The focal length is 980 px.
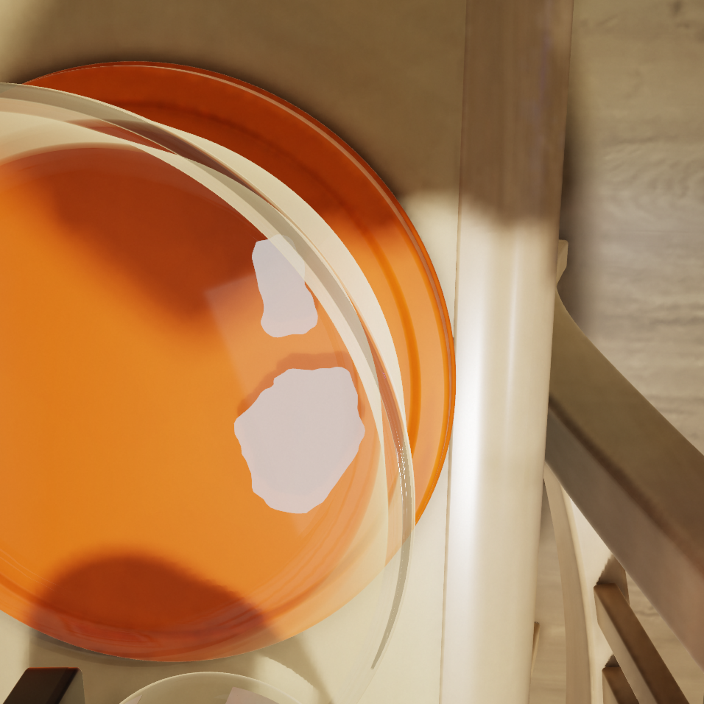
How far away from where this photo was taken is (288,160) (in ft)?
0.767

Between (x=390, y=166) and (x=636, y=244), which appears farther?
(x=636, y=244)

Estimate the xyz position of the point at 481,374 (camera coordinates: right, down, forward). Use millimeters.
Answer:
(33, 6, 248)

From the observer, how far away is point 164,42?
23.9 cm

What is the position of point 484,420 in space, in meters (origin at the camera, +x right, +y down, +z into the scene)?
(0.034, 0.018, 0.251)

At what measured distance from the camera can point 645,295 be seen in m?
1.004

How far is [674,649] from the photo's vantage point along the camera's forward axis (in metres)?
1.088

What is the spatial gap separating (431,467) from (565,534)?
278mm

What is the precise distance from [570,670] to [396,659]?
311mm

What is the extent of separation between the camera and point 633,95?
961 millimetres

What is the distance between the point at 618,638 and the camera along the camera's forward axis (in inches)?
17.27

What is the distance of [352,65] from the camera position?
0.771 feet

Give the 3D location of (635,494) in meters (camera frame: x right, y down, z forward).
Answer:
(0.092, 0.046, 0.313)

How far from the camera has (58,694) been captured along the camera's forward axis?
118mm

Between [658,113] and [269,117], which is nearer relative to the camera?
[269,117]

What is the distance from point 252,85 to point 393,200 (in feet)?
0.143

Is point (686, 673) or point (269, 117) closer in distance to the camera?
point (269, 117)

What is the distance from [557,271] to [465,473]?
0.653 m

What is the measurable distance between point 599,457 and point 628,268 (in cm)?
69.1

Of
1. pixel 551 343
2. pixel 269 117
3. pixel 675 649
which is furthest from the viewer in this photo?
pixel 675 649

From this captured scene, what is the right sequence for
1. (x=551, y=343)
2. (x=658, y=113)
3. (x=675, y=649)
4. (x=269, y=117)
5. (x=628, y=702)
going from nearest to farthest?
(x=269, y=117)
(x=551, y=343)
(x=628, y=702)
(x=658, y=113)
(x=675, y=649)

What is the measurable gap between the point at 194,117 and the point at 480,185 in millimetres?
70

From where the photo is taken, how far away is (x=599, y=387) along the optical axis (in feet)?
1.433
